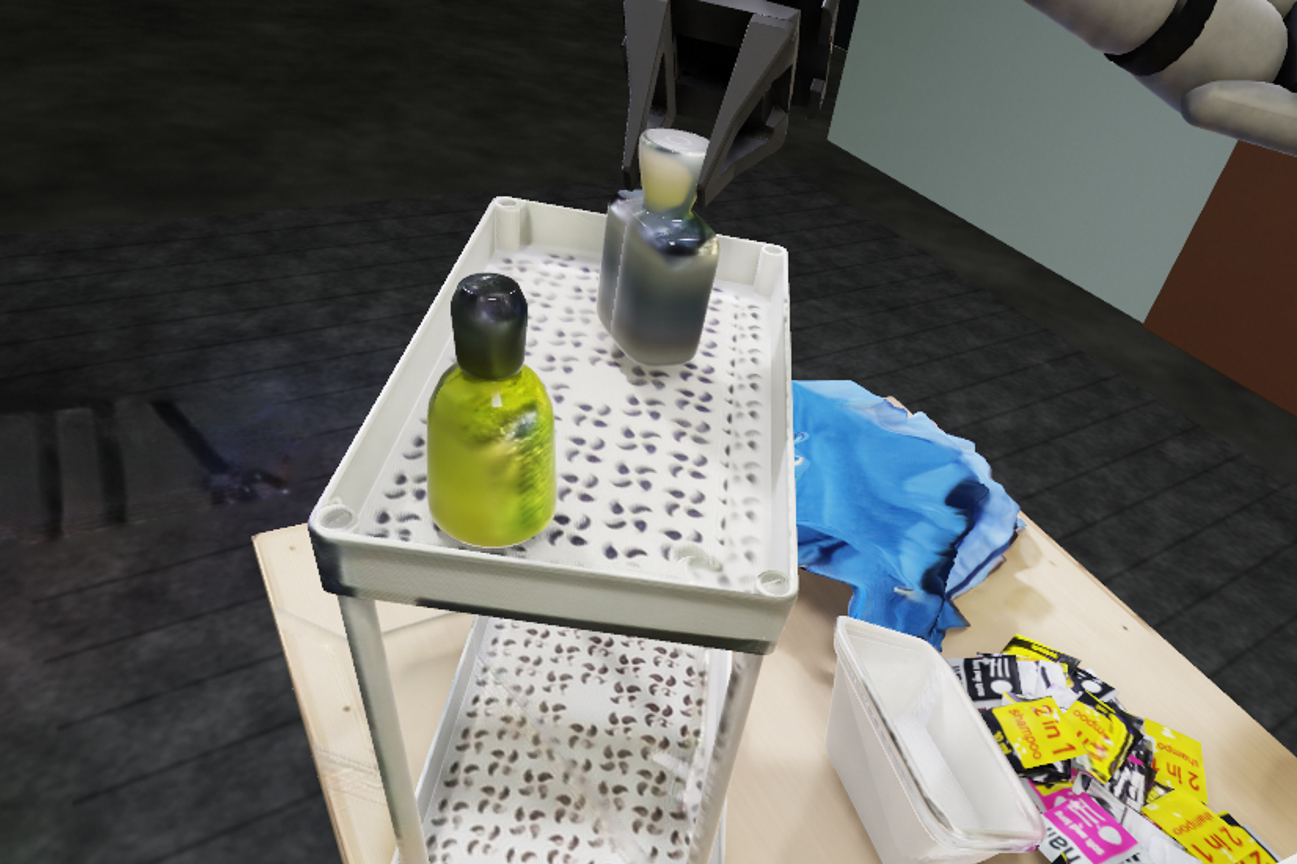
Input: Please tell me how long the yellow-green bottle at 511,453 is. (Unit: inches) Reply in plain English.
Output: It measures roughly 3.9 inches.
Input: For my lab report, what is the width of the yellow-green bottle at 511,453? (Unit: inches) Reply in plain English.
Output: Somewhere near 1.7 inches.
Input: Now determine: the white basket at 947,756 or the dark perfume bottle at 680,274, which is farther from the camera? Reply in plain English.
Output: The white basket is the more distant one.
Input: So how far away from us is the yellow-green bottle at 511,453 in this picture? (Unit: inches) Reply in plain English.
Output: Approximately 12.4 inches.
